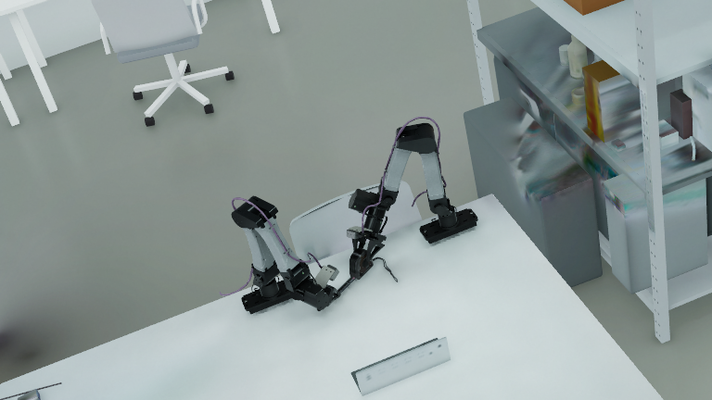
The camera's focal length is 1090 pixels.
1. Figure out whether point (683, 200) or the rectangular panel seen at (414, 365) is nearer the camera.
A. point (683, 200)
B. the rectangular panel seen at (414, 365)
B
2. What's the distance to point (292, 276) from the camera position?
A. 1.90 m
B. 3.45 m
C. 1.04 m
B
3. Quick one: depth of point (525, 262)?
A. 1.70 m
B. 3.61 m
B
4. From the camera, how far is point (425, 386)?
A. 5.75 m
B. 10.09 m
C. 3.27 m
C
